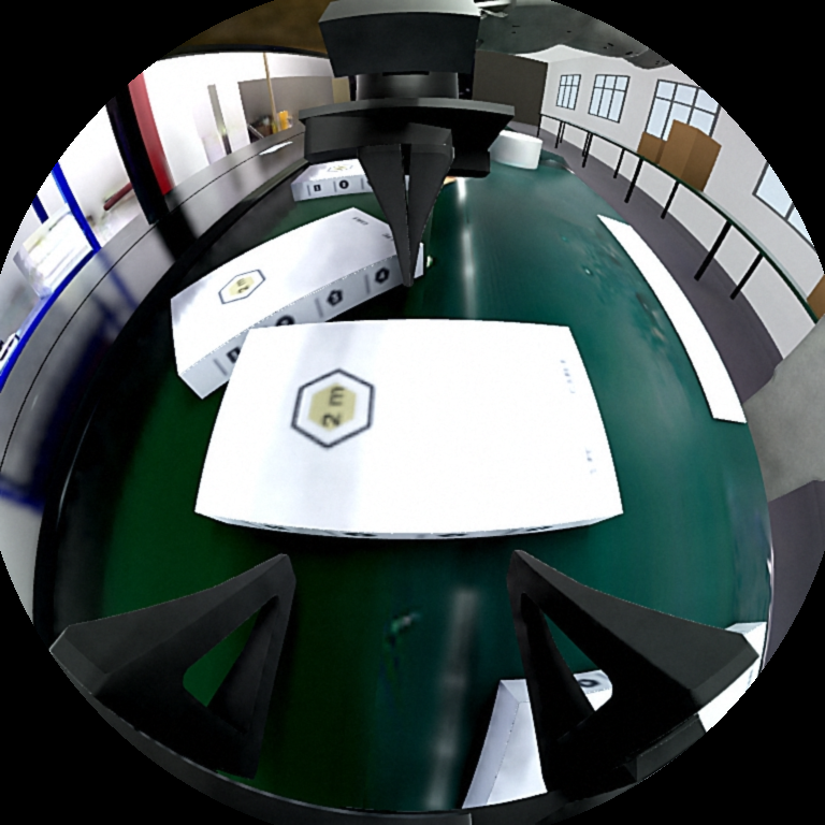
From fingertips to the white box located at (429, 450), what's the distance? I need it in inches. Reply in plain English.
It's 2.0 inches.

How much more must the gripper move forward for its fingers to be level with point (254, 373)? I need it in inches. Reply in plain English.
Looks like 2.7 inches.

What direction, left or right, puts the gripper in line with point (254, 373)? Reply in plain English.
Left, judging by the image.

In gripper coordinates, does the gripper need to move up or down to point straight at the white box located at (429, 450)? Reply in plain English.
For pointing at the white box located at (429, 450), the required vertical shift in the end effector's frame is up.

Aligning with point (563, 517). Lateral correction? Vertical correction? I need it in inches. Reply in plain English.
The move is 2.6 inches to the right and 0.2 inches up.

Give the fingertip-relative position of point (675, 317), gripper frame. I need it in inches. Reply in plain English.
The move is 10.7 inches to the right, 4.5 inches up and 6.2 inches forward.

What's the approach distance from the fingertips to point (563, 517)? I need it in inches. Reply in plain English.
0.7 inches from the fingertips.

